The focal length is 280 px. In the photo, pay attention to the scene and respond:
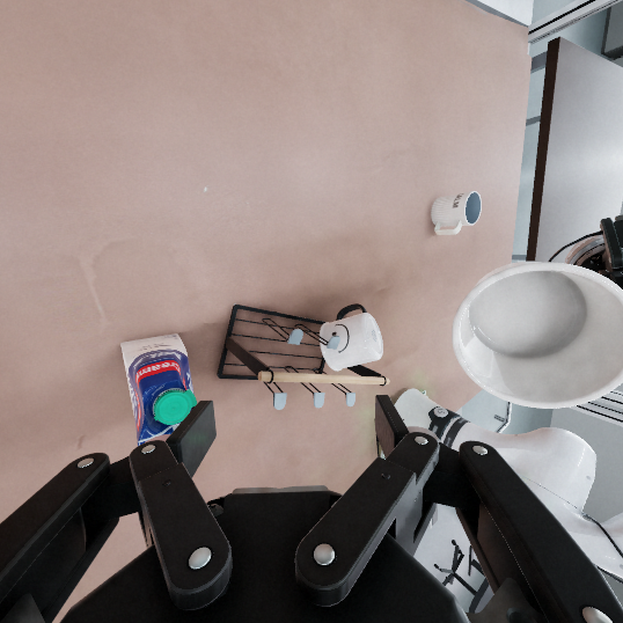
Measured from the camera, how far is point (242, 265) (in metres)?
0.485

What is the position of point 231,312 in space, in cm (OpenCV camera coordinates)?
(-13.9, 0.2, 48.8)

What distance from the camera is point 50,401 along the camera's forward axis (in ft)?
1.225

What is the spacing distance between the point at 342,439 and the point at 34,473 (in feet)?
1.883

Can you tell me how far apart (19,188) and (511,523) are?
19.60 inches

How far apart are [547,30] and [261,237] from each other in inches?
42.72

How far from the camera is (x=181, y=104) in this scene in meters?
0.396

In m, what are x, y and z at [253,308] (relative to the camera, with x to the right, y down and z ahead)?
(-0.103, -0.005, 0.499)

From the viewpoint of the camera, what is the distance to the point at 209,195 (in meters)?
0.436

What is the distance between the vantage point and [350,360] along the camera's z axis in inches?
19.06

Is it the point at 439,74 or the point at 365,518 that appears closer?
the point at 365,518

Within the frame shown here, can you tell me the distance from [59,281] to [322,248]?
411 mm

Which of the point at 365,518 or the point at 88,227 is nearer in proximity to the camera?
the point at 365,518

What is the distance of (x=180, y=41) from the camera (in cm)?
38.3

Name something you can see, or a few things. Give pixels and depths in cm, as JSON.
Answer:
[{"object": "black rack", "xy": [254, 364], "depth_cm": 38.5}, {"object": "white cup", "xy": [565, 335], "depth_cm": 22.7}]

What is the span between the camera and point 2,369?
0.344 m

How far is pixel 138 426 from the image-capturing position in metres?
0.302
